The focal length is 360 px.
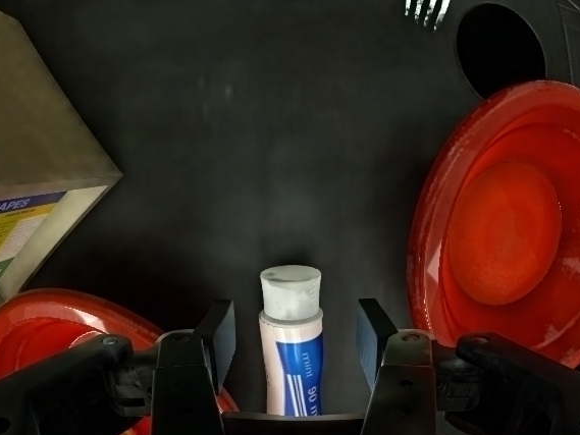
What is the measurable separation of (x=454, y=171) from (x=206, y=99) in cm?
12.9

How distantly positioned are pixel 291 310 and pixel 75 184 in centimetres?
11.3

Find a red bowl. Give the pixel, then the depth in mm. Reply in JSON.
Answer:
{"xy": [573, 215], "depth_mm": 187}

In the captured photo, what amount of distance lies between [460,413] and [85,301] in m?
0.153

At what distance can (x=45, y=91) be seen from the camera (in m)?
0.152

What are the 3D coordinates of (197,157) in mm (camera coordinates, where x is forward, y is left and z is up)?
(184, 50, 32)

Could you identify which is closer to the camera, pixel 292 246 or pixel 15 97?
pixel 15 97

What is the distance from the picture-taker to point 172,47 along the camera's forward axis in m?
0.175

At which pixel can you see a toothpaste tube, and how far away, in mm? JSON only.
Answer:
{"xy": [282, 359], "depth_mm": 165}

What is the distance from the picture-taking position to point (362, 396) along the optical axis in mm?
209

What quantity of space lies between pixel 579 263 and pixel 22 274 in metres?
0.363

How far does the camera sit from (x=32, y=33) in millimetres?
168

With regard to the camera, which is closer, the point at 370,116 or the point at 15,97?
the point at 15,97

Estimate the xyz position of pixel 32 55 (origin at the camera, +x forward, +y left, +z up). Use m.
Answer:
(0.160, 0.156, 0.094)

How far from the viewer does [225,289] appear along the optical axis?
195mm

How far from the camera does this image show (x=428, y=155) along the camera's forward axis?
0.615 feet

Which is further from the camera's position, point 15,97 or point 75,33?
point 75,33

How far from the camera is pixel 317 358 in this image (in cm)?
16.9

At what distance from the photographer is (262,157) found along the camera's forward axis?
18.5cm
